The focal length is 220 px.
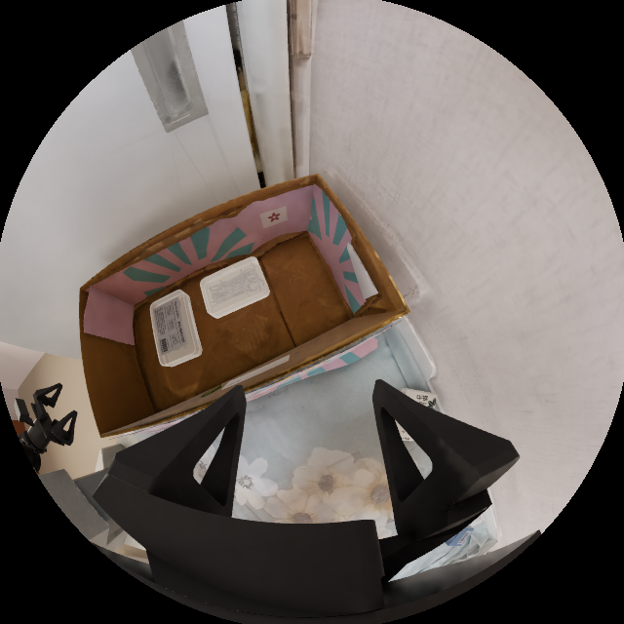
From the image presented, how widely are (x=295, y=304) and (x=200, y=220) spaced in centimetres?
14.7

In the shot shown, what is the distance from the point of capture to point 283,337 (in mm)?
255

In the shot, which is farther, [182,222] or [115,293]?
[115,293]

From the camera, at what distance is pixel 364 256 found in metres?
0.19

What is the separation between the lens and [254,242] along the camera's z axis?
25.3cm

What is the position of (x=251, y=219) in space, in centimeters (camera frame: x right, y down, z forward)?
(-6.7, -10.1, 22.1)

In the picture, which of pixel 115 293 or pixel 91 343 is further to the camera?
pixel 115 293

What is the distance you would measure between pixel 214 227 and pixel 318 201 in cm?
11.5

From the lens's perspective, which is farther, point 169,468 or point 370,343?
point 370,343

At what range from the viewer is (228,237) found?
0.23m

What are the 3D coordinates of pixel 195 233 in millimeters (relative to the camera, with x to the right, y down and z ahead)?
(-124, -83, 201)

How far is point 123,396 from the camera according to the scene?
18.3 cm

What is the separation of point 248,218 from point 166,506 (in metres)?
0.24

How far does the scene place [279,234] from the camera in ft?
0.86

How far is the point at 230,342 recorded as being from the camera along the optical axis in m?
0.25

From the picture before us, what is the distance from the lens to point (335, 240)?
22.0 cm

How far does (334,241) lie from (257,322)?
13.0cm
